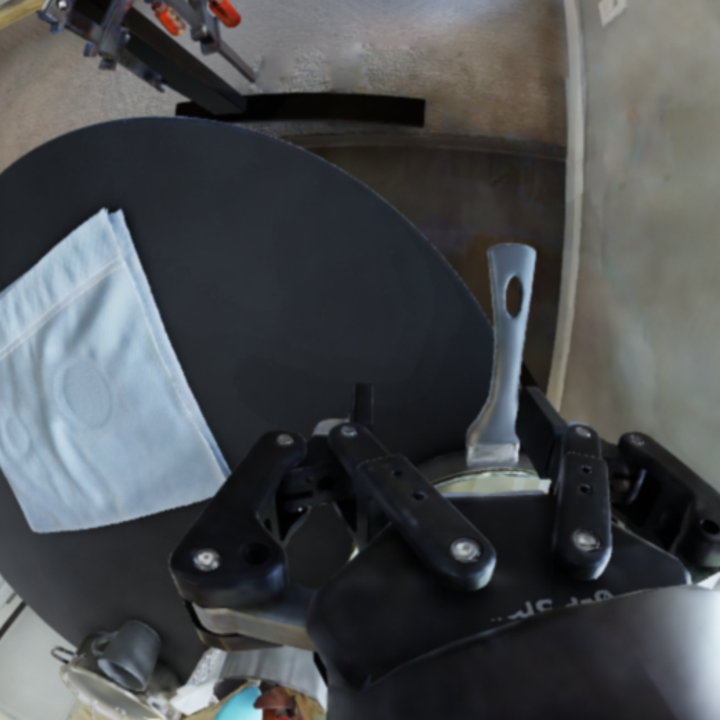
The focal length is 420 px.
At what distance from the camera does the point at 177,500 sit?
0.44 meters

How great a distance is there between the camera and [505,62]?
903 millimetres

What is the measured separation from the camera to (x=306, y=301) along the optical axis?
380 millimetres

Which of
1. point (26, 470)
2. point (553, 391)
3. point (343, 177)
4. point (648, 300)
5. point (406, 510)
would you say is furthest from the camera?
point (553, 391)

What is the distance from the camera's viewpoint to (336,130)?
1.00 metres

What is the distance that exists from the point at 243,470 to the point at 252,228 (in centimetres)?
31.1

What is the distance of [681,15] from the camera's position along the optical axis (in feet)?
1.28

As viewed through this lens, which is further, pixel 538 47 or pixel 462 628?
pixel 538 47

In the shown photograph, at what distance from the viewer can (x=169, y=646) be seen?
1.850ft

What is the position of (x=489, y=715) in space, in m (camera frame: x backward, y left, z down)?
(-0.028, -0.012, 0.034)

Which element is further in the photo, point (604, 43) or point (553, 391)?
point (553, 391)

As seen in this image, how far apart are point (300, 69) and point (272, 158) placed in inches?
34.34

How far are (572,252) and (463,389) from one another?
2.667 ft

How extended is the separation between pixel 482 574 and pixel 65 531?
27.20 inches

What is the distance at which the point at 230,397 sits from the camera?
1.354 feet

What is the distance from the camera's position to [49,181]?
35.9 cm

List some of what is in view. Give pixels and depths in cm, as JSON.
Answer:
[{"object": "light blue towel", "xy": [46, 369], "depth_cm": 40.8}, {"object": "frying pan", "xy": [487, 442], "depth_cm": 33.8}, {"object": "gray mug", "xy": [134, 665], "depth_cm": 46.7}]

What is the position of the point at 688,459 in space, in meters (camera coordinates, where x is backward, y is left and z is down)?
(-0.510, -0.523, 0.157)
